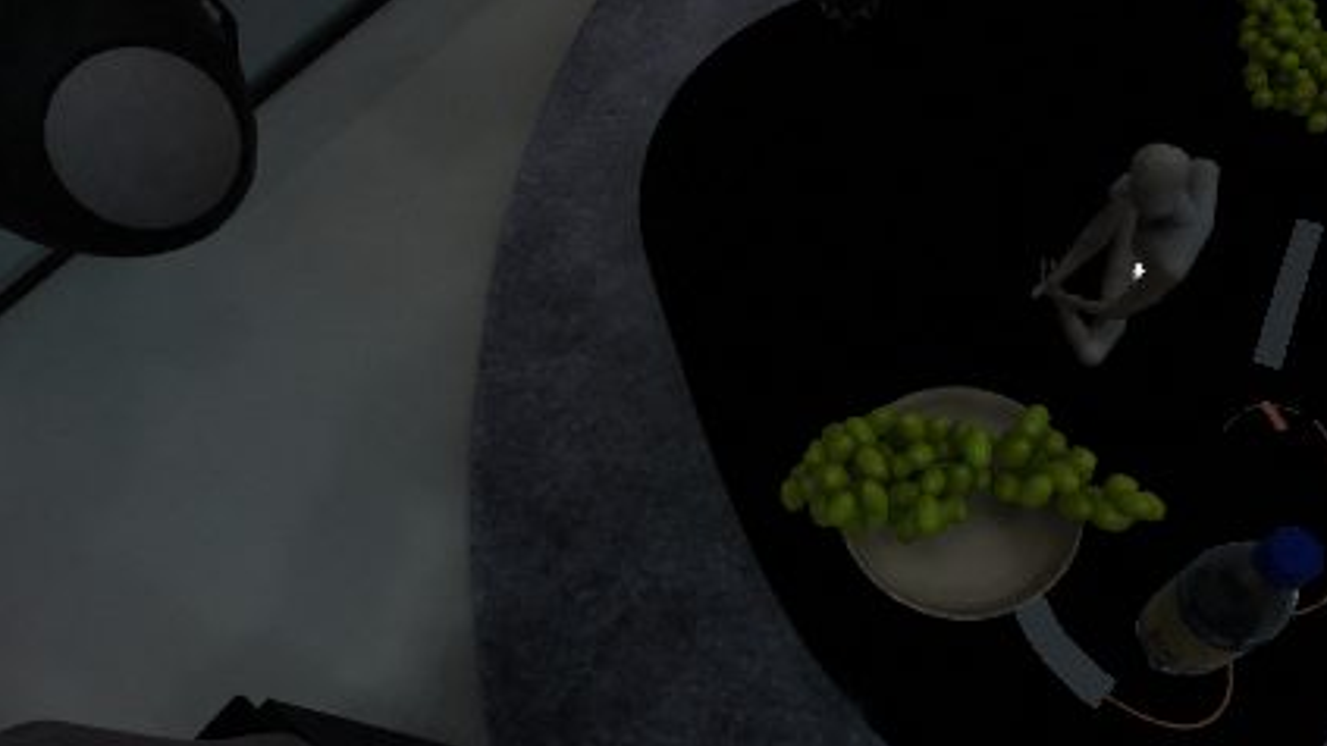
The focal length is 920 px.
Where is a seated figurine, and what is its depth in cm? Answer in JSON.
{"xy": [1156, 199], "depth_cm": 66.1}
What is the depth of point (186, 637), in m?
1.163
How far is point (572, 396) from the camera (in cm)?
127.2
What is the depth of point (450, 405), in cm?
128.6
